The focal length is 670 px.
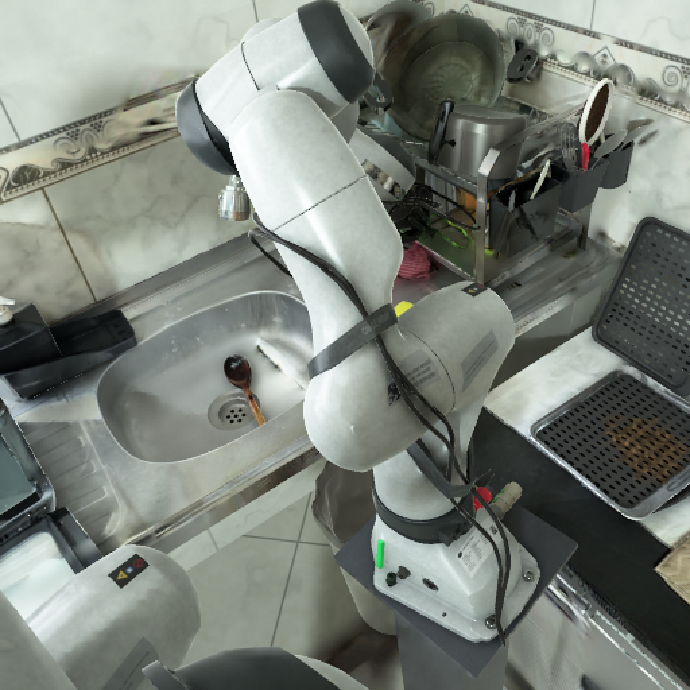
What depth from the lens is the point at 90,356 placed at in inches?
48.43

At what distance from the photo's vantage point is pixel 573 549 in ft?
2.904

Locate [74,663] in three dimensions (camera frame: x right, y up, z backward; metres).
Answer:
(-0.186, -0.219, -0.463)

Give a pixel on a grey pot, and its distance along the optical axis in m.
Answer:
(456, 140), 1.086 m

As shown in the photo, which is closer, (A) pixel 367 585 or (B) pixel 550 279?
(A) pixel 367 585

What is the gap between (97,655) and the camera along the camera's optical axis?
46.9cm

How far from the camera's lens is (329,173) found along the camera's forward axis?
1.964 feet

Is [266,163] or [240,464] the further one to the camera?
[240,464]

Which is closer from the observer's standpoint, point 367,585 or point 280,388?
point 367,585

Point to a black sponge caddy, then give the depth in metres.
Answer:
[104, 340], 1.272 metres

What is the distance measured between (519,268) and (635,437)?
1.182 ft

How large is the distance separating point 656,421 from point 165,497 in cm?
83.5

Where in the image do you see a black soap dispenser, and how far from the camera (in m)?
[24,337], 1.143 m

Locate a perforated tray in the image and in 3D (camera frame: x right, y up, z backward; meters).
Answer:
(634, 514), at (0.444, -0.260, -1.034)

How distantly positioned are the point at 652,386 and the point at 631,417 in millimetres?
88

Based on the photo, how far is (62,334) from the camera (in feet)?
4.191

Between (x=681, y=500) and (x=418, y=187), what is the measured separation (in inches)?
27.73

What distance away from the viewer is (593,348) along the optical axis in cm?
132.3

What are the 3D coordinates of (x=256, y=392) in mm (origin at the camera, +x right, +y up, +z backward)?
(-174, -94, -1325)

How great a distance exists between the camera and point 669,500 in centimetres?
106.7

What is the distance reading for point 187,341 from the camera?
1.355m
